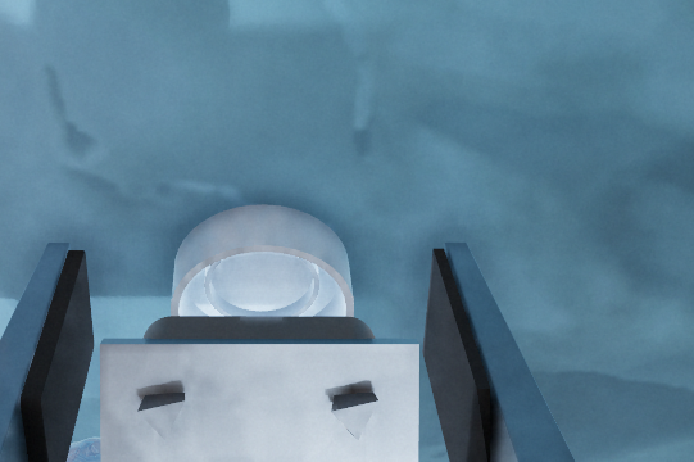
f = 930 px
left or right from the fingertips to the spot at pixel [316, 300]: Right
